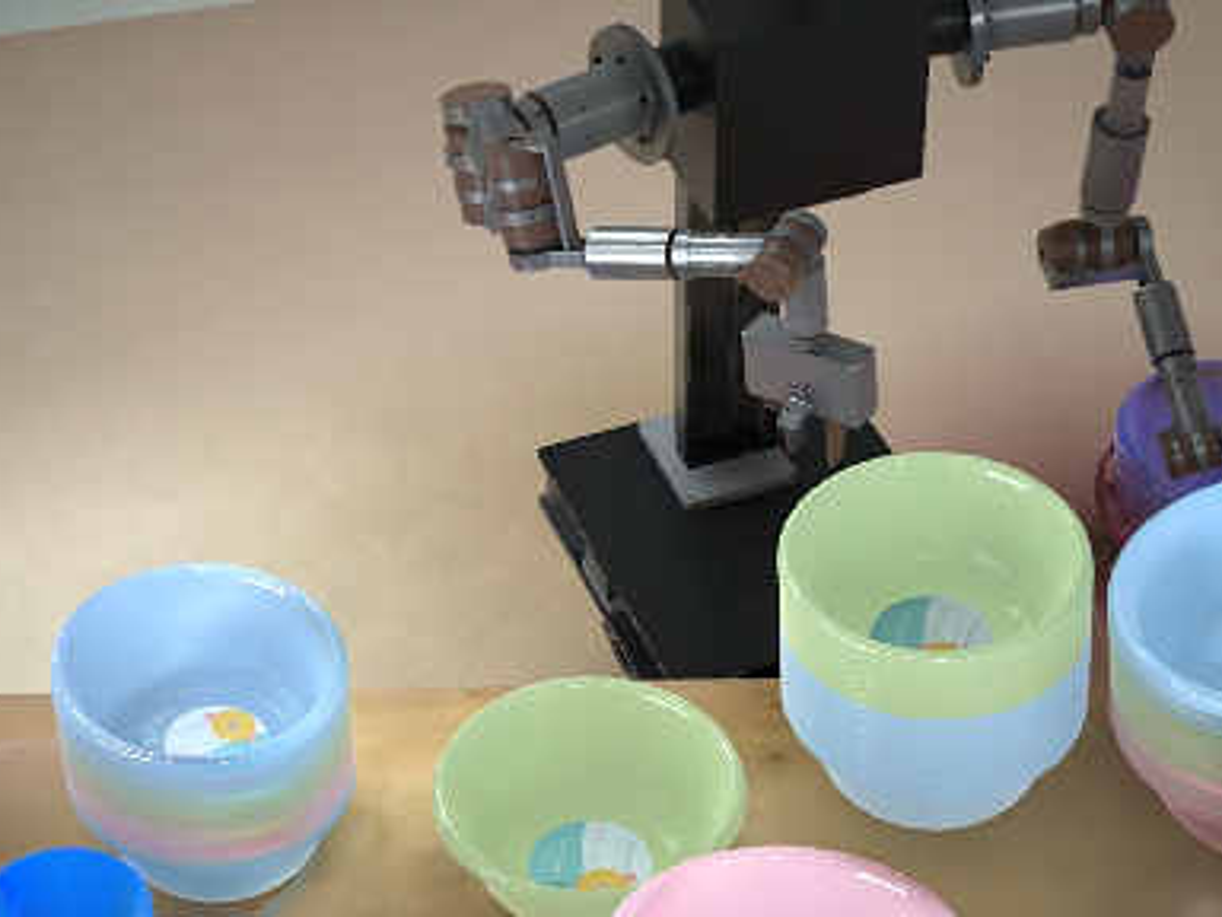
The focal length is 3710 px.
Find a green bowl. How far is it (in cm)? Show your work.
Position in the image: (867, 552)
Endpoints: (776, 561), (1091, 561)
Apparent size = 1091 − 776 = 315 px
True size ≈ 34.6 cm
Depth = focal length × true size ÷ apparent size = 3710 × 34.6 ÷ 315 = 407.5 cm
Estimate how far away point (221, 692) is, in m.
4.20
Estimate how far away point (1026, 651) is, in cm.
399.5
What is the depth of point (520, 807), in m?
4.24
